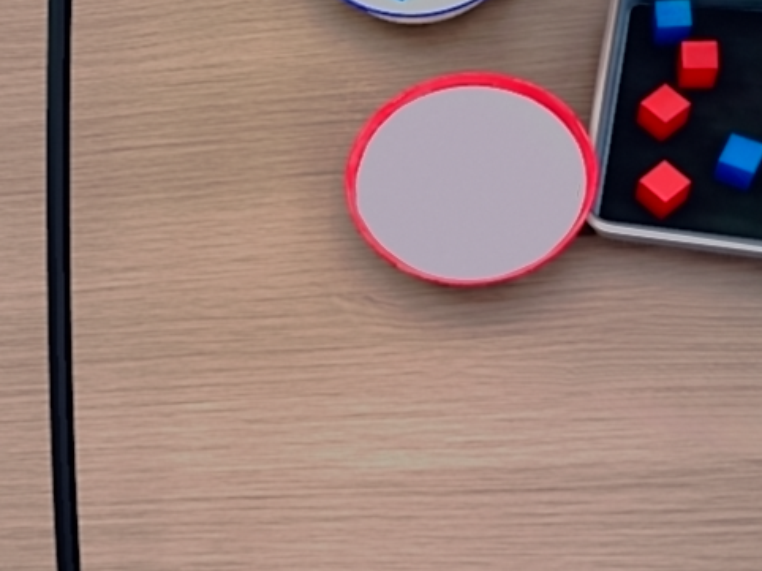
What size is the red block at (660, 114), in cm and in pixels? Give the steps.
True size ~ 2.6 cm
Edge pixels: (648, 130), (678, 93)
Apparent size = sqrt((678 - 648)**2 + (130 - 93)**2) = 48 px
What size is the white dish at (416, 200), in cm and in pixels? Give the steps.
True size ~ 14.1 cm
Edge pixels: (345, 178), (597, 178)
Apparent size = 597 - 345 = 252 px
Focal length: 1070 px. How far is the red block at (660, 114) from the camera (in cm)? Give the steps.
Depth = focal length * true size / apparent size = 1070 * 2.6 / 48 = 58.0 cm
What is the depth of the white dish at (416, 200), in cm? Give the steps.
Depth = focal length * true size / apparent size = 1070 * 14.1 / 252 = 59.9 cm
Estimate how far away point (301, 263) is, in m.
0.64
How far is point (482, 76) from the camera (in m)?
0.63
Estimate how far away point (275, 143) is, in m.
0.68
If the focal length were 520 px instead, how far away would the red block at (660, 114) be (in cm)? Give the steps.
Depth = focal length * true size / apparent size = 520 * 2.6 / 48 = 28.2 cm
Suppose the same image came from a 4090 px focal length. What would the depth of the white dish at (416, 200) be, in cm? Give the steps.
Depth = focal length * true size / apparent size = 4090 * 14.1 / 252 = 228.8 cm
